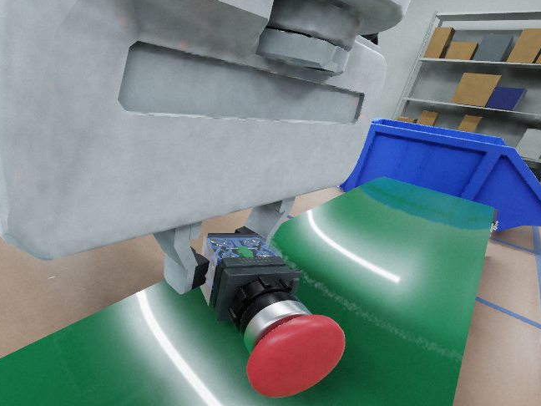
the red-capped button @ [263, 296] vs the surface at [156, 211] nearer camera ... surface at [156, 211]
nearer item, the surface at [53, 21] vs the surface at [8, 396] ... surface at [53, 21]
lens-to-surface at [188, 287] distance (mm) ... 129
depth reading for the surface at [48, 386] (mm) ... 90
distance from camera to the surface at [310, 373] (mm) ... 103
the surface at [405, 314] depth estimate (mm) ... 201
